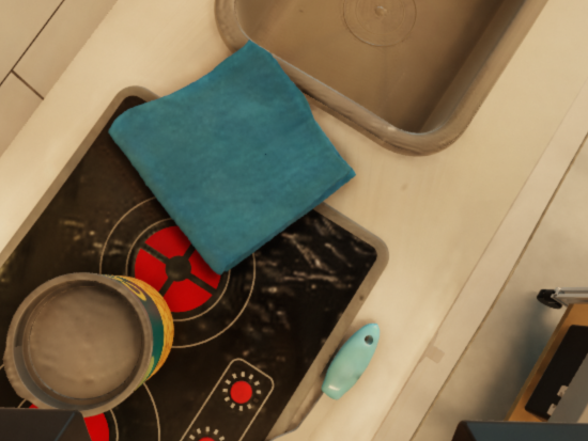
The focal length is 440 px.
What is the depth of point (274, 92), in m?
0.27
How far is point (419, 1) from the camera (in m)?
0.36
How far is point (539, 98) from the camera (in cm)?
28.4
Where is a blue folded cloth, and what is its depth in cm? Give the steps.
Location: (203, 160)
Opposite edges: (160, 203), (304, 96)
Apparent size = √((304 - 160)² + (203 - 96)²) = 179 px
Real size ≈ 10.7 cm
Depth = focal length · real size / apparent size = 440 · 10.7 / 179 = 26.3 cm
